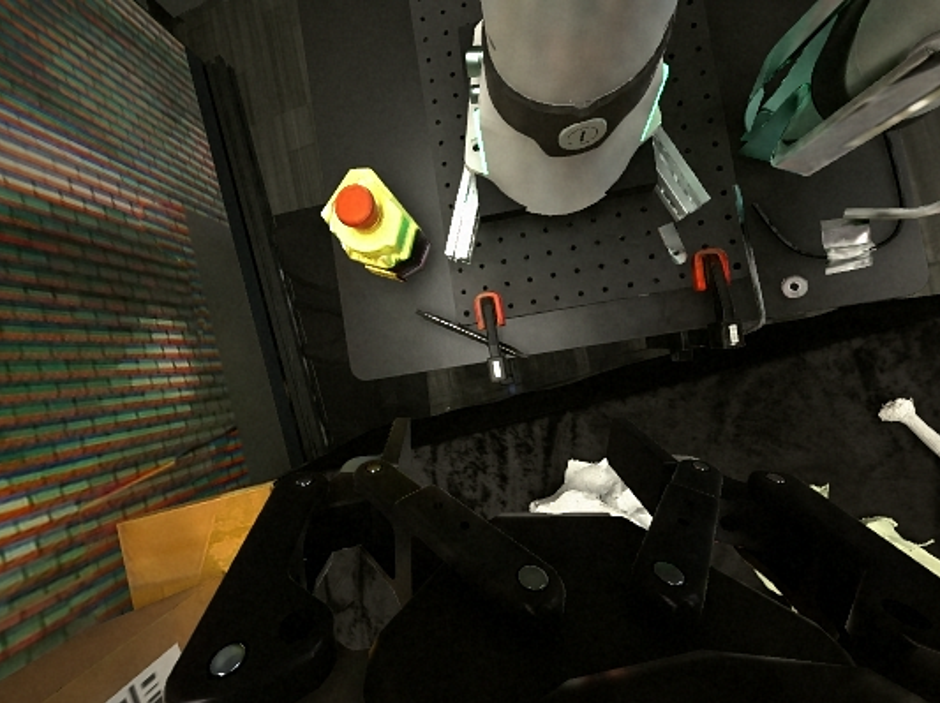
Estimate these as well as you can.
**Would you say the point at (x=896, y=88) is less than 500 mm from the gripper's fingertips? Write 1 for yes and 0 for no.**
1

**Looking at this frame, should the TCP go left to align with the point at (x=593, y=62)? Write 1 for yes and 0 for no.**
0

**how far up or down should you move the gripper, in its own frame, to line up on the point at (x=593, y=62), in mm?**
up: 177

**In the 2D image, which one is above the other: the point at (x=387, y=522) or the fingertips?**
the fingertips

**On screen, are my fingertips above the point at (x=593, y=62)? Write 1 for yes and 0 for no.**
0

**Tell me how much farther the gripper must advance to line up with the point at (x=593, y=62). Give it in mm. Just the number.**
67

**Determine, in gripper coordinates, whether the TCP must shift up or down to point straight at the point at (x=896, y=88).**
up

